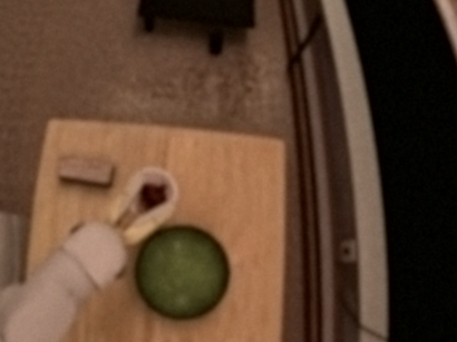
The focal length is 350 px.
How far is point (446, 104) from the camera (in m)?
0.708
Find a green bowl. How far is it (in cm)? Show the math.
Position in the image: (185, 285)
Opposite edges: (135, 272), (230, 272)
Apparent size = 230 - 135 = 95 px
Physical size ≈ 20.6 cm
Distance from the camera = focal length × physical size / apparent size = 350 × 20.6 / 95 = 75.9 cm
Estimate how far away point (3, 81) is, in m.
1.220
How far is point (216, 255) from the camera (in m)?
0.764
